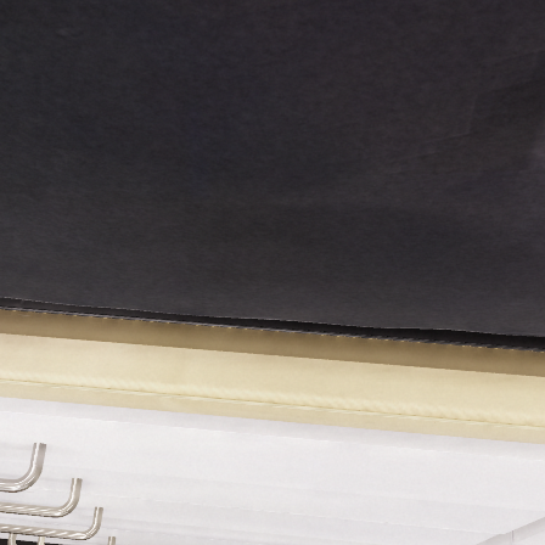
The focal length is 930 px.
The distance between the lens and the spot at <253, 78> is 23.9 centimeters.
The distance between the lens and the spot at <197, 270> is 35.6 centimeters.
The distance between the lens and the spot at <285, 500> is 67.9 centimeters.
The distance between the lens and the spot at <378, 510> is 68.2 centimeters.
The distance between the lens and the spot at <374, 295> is 37.0 centimeters.
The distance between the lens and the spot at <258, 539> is 86.9 centimeters.
